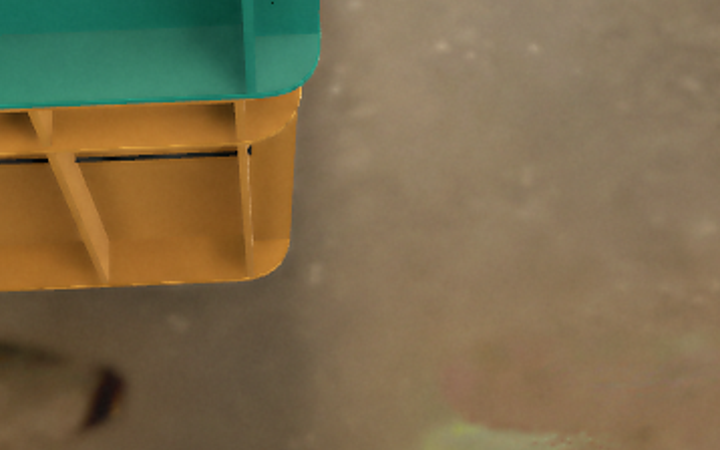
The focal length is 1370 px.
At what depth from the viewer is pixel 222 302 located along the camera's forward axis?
0.531 metres

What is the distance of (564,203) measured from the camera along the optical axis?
1.817ft

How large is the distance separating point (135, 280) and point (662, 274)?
206 mm

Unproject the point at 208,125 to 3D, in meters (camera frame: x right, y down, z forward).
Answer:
(-0.044, -0.029, 0.394)

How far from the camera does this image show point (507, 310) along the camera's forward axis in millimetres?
537

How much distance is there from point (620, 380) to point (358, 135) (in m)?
0.141

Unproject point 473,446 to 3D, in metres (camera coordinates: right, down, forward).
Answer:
(0.042, 0.083, 0.517)

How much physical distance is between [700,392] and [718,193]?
0.272 ft

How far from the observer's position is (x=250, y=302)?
1.746 ft

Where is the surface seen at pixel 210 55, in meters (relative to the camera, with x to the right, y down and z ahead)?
(-0.040, -0.046, 0.364)

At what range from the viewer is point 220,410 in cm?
51.7

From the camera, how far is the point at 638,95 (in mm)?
573

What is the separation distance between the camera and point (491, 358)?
0.530 metres

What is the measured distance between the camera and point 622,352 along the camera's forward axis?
53.3cm

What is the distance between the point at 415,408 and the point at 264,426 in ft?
0.189

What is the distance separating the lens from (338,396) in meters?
0.521
